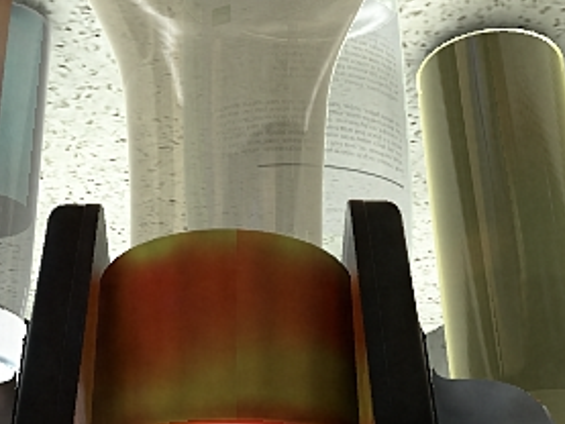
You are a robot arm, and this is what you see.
### What's the camera's distance to the oil bottle at (547, 290)?
[A] 64.1 cm
[B] 29.9 cm
[C] 43.8 cm
[D] 20.4 cm
C

### Tell me how far into the scene pixel (357, 337) sits, measured from the camera.
[A] 26.9 cm
[B] 6.3 cm
[C] 3.1 cm
[D] 13.0 cm
D

### How far is pixel (345, 410) located from the oil bottle at (547, 290)?
[A] 32.5 cm
[B] 17.2 cm
[C] 61.5 cm
A

### Which is at a greater distance from the camera, pixel (433, 337) or pixel (498, 15)?
[A] pixel (498, 15)
[B] pixel (433, 337)
B

### How far does pixel (127, 304) lie from the point of view of this shot?
[A] 12.8 cm
[B] 20.6 cm
A

### What's the depth to pixel (343, 380)?
[A] 23.7 cm
[B] 12.7 cm
[C] 43.9 cm
B

### What depth does the camera see pixel (345, 410) at?
[A] 26.1 cm
[B] 6.0 cm
[C] 54.2 cm
[D] 12.6 cm
D

